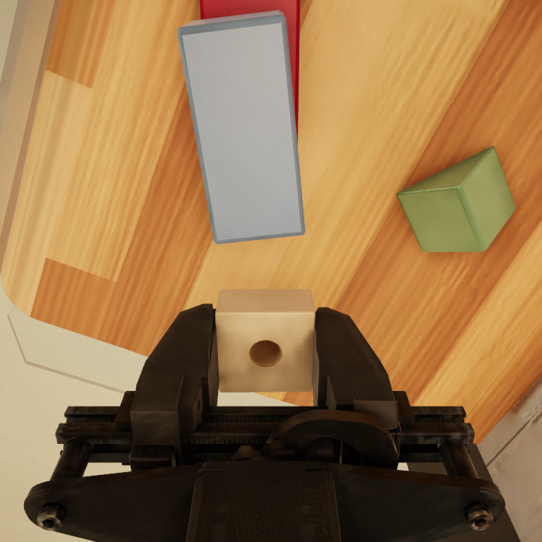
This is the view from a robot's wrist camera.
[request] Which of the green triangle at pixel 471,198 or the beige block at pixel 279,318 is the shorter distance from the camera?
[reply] The beige block.
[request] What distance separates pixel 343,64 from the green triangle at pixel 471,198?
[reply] Roughly 6.6 cm.
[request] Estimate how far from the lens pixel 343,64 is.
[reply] Roughly 19.6 cm.
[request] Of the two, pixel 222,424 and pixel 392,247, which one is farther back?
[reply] Pixel 392,247.
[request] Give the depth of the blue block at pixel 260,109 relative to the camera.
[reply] Roughly 14.6 cm.
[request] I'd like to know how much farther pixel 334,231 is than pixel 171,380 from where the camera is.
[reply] Roughly 9.0 cm.
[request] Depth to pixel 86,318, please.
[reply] Roughly 24.3 cm.
